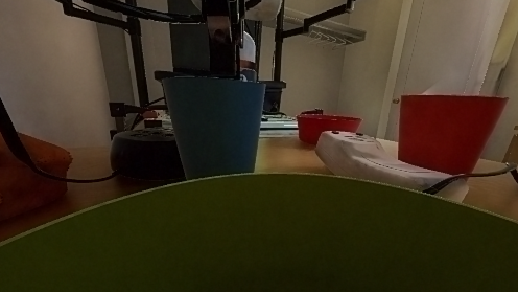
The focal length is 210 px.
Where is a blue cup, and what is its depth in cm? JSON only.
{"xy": [226, 113], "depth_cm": 13.4}
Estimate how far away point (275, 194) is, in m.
0.078
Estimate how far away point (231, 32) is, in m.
0.167
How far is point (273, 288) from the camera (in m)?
0.082
